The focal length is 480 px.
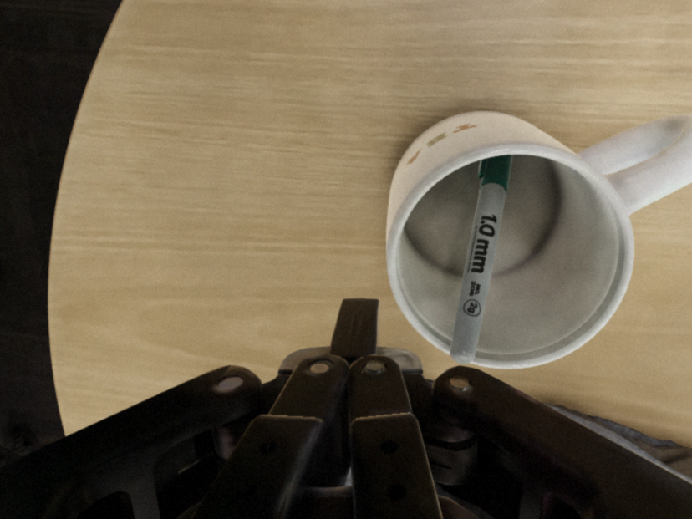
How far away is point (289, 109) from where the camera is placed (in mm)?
263

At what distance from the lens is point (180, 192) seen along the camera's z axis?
0.290 metres

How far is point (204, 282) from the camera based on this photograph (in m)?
0.308

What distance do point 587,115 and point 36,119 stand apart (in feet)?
3.958

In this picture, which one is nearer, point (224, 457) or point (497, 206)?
point (224, 457)

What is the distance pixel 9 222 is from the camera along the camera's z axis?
1.214m

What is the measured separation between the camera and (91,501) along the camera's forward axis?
86mm

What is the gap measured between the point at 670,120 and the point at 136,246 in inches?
11.51

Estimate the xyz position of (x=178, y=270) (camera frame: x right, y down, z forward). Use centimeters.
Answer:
(-10.2, 0.6, 30.8)

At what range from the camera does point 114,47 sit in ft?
0.878

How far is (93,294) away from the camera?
0.323 meters

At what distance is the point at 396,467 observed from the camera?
2.87 inches

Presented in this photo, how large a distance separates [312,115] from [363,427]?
211 mm

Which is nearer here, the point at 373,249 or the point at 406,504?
the point at 406,504

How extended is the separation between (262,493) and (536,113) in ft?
0.769

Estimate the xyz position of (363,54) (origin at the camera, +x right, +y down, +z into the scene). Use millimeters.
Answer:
(10, -108, 247)

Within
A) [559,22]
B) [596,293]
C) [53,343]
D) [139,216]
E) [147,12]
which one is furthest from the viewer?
[53,343]
